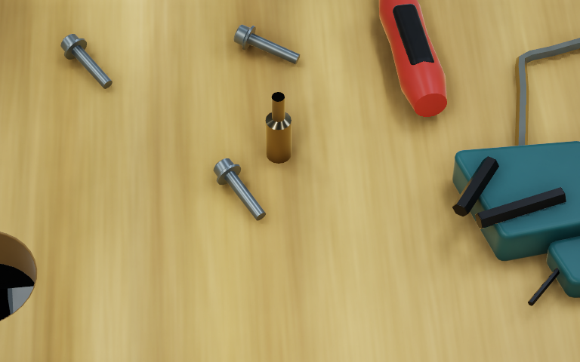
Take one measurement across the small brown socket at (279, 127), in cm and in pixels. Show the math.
Real size ≈ 1.2 cm
Edge pixels: (265, 127), (291, 127)
Size in the image = 291 − 265 = 26 px
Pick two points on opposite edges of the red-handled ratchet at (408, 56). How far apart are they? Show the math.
Real size ≈ 2.0 cm
Edge pixels: (394, 61), (434, 49)
Size in the image = √((434 − 394)² + (61 − 49)²) = 42 px
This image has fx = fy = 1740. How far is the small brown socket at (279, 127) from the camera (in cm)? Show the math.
Depth = focal length × real size ÷ size in the image = 1740 × 1.2 ÷ 26 = 80.3 cm
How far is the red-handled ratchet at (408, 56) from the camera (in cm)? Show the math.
Depth = focal length × real size ÷ size in the image = 1740 × 2.0 ÷ 42 = 82.9 cm
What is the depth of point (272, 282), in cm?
77.2
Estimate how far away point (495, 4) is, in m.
0.882
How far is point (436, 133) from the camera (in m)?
0.827
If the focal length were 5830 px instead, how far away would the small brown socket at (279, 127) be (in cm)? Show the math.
Depth = focal length × real size ÷ size in the image = 5830 × 1.2 ÷ 26 = 269.1 cm
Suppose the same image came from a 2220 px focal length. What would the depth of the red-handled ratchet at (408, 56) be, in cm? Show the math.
Depth = focal length × real size ÷ size in the image = 2220 × 2.0 ÷ 42 = 105.7 cm
